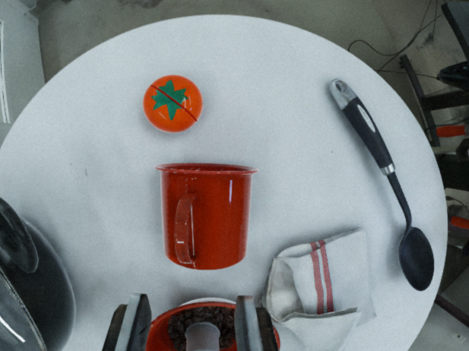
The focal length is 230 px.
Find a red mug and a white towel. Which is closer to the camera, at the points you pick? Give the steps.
Red mug: at (212, 219), depth ≈ 17.2 cm
White towel: at (340, 293), depth ≈ 24.0 cm
Compare the depths: 17.2 < 24.0
Closer: red mug
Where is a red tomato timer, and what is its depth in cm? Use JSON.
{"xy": [171, 103], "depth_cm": 19.2}
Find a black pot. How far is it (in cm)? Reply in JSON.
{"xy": [25, 241], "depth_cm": 14.7}
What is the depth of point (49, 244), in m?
0.257
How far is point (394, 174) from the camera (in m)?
0.219
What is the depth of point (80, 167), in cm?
24.7
